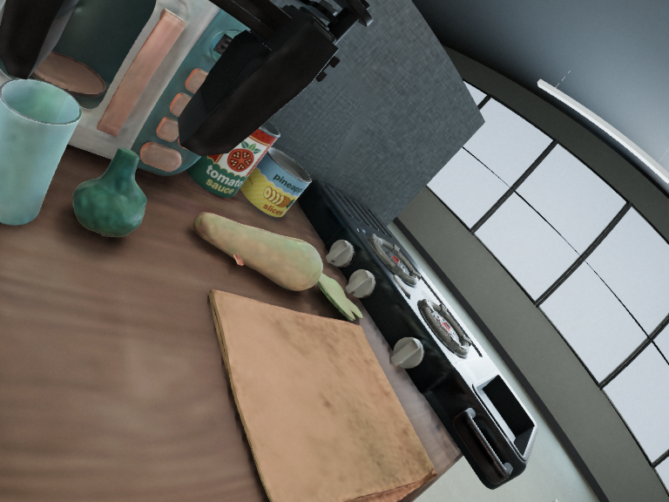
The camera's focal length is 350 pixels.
What is the distance between the camera and the towel @ <300, 443> (centimetres)? No need to be exact. Just the number. -> 17
how far the towel @ <300, 443> from the toy vegetable @ <289, 273>
(Unit: centimetres) No need to be exact. Just the number. -> 14
need distance the green broccoli @ <105, 198> to the black toy stove @ <445, 375>
(Unit: centimetres) No need to be exact. Just the number. -> 32
What is the distance between the camera and the black toy stove @ <445, 375> (centimetres)? No need to be exact. Just the number. -> 31
